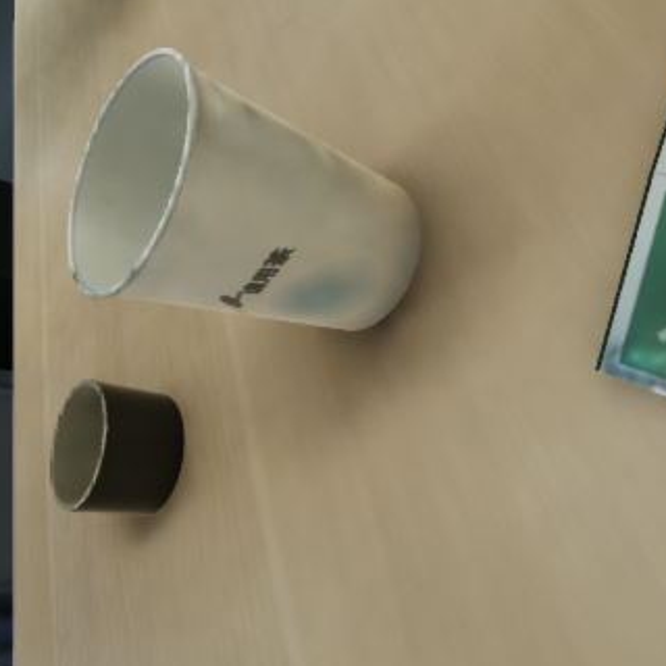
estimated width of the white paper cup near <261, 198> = 0.060 m.
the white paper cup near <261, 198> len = 0.109 m.
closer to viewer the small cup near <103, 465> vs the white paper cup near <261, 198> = The white paper cup.
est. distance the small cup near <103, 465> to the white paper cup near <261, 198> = 0.156 m.
